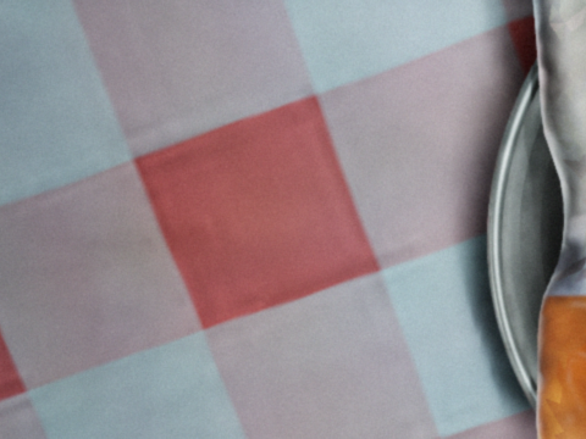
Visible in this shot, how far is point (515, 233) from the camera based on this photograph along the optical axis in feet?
0.588

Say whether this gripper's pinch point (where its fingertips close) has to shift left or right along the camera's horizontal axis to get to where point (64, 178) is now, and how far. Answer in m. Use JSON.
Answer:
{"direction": "left", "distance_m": 0.044}

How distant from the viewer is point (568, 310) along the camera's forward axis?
0.166 metres

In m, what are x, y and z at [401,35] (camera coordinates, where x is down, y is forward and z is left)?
(-0.037, 0.180, -0.022)

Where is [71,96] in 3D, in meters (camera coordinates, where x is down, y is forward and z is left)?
(-0.025, 0.182, 0.045)

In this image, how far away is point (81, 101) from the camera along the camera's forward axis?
182 mm

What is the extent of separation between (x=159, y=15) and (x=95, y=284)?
58 millimetres

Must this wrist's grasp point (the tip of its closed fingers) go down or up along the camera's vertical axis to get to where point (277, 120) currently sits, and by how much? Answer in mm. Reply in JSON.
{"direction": "up", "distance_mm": 44}

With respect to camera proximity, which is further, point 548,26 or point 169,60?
point 169,60

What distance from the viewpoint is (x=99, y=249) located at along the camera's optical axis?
18.8 centimetres

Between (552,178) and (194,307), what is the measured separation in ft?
0.261

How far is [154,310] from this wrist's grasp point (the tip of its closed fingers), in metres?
0.087

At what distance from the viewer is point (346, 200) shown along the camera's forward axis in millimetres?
186

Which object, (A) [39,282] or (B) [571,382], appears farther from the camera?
(A) [39,282]

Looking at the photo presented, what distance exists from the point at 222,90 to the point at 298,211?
0.097 ft

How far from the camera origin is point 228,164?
0.185m

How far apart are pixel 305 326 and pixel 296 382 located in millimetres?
13

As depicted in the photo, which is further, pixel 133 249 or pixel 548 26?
pixel 133 249

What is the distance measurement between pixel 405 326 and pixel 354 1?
2.73 inches

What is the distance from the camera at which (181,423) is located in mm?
196

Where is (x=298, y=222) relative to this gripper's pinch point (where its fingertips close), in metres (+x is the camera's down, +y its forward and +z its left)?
(-0.023, 0.079, -0.005)

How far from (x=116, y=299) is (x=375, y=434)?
6.4 centimetres

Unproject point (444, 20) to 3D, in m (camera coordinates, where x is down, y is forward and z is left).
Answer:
(-0.040, 0.180, -0.031)

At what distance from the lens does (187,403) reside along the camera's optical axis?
195 mm

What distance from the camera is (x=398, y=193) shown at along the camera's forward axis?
18.6 cm
